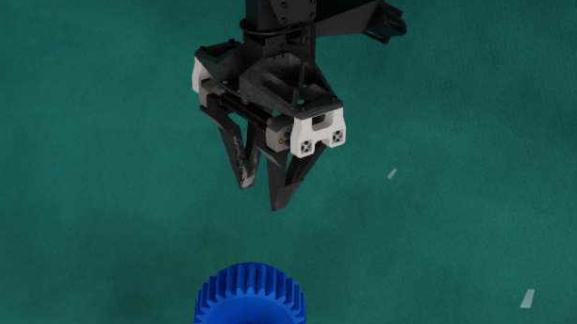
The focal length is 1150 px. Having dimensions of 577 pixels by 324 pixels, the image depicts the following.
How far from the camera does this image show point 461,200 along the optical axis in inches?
45.33

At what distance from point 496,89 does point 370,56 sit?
5.20 inches

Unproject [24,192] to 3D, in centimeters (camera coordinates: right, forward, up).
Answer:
(-26.2, 114.2, -3.1)

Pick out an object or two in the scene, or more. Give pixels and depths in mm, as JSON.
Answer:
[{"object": "blue gear", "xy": [249, 298], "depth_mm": 965}]

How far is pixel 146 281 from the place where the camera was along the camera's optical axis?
3.719 ft

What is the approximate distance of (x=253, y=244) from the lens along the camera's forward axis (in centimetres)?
114.1

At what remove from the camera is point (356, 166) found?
3.784 feet

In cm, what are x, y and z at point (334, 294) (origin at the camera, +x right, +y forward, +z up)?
(4.5, 113.6, -13.1)

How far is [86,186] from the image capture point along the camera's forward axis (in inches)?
45.05

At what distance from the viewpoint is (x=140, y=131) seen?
3.782 ft

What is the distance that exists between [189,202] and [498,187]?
0.311 m

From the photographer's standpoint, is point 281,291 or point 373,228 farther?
point 373,228

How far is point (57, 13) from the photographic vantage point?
1166mm

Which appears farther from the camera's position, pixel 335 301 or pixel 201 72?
pixel 335 301

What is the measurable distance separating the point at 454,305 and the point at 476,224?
3.31 inches

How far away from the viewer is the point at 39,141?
114.9 cm

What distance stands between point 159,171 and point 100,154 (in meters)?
0.062

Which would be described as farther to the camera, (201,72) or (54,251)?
(54,251)
